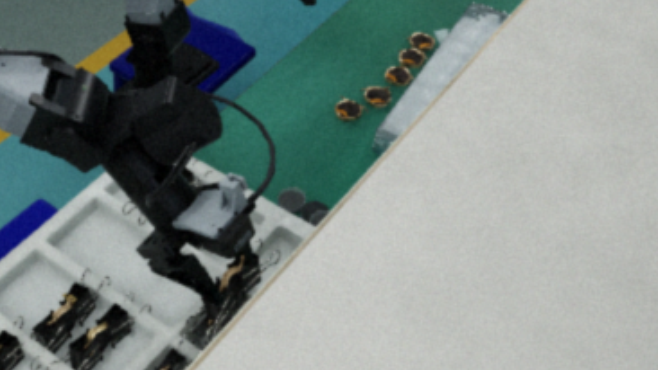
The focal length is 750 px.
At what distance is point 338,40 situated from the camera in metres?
1.272

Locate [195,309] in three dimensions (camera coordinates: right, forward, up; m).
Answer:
(-0.157, 0.868, -0.146)

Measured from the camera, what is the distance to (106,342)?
2.784ft

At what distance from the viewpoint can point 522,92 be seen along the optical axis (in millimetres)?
840

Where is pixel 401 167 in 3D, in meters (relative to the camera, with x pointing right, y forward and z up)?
(0.072, 0.756, 0.017)

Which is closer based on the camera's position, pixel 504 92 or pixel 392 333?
pixel 392 333

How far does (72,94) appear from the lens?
2.215 ft

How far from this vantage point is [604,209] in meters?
0.741

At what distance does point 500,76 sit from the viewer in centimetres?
85.5

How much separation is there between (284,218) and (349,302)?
1.071ft

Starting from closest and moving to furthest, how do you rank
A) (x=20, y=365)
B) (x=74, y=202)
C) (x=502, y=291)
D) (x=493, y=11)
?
(x=502, y=291)
(x=20, y=365)
(x=74, y=202)
(x=493, y=11)

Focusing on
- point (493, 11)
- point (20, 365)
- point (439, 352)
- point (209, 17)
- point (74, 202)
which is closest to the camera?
point (439, 352)

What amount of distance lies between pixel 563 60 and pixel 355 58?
1.422ft

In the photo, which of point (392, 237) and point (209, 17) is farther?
point (209, 17)

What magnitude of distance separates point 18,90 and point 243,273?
12.08 inches

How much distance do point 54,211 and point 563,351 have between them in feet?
3.732

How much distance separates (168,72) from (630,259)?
27.71 inches

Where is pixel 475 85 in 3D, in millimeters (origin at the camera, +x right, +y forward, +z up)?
(160, 842, 109)

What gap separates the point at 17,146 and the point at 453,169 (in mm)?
1617

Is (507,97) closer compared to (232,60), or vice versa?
(507,97)

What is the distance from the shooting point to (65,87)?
67.9 cm

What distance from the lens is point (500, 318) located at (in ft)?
2.142

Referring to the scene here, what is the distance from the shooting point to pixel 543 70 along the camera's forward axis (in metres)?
0.866
